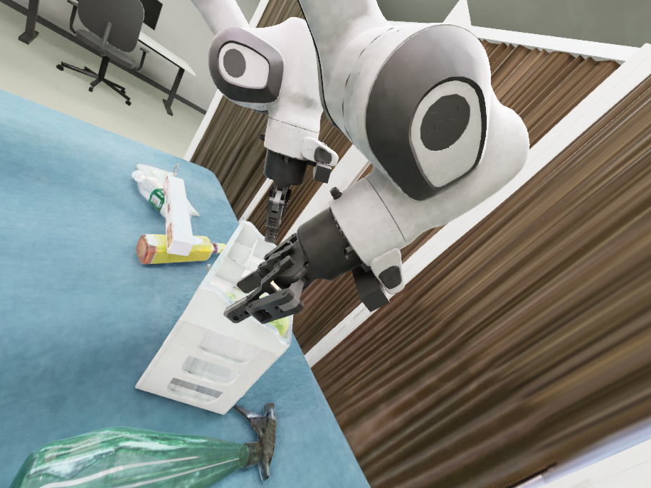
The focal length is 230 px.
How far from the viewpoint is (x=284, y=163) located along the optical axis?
0.377 m

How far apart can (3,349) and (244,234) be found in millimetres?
354

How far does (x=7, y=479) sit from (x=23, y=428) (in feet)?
0.154

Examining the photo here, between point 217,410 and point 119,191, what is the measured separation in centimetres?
66.2

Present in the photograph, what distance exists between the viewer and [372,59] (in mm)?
144

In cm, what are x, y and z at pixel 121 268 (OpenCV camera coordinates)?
(-44.2, 5.1, 49.5)

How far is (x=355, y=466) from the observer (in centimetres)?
48.5

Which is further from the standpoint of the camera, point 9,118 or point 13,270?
point 9,118

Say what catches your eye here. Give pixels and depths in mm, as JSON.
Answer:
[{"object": "clear plastic bottle", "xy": [152, 195], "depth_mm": 676}, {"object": "long white box", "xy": [179, 242], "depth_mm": 518}]

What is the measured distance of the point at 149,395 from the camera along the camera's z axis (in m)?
0.370

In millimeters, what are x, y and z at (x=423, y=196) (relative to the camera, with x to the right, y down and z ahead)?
(81, -39, 183)

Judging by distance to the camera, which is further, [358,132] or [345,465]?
[345,465]

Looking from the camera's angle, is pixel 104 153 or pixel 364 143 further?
pixel 104 153

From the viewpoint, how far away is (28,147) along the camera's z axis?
0.582 meters

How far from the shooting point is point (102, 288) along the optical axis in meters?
0.443

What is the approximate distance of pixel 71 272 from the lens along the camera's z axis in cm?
43.2

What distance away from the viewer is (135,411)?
0.347 meters

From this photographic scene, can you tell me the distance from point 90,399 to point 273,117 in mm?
491
